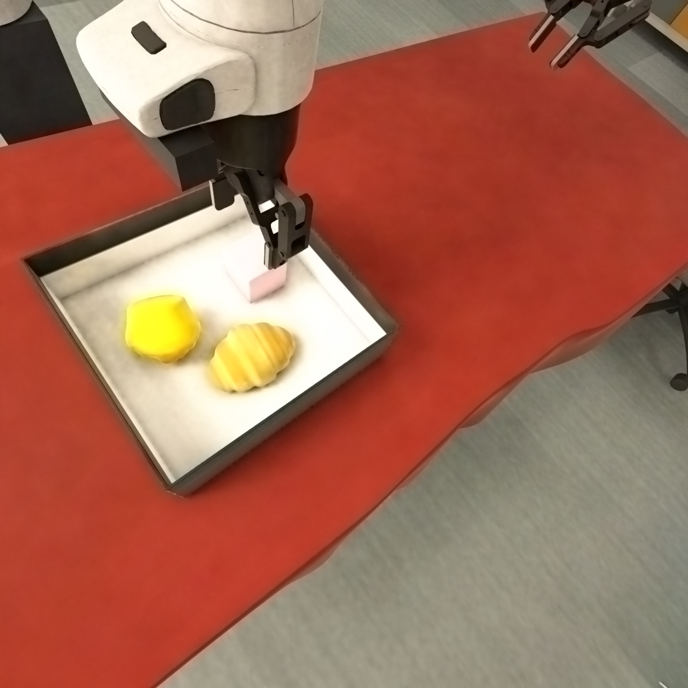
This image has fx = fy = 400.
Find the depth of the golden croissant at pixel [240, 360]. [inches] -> 15.3 inches.
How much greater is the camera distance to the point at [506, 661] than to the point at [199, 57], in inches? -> 32.3 inches.
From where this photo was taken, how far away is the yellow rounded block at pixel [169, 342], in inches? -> 14.4 inches.
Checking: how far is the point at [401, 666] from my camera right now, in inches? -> 38.5 inches.
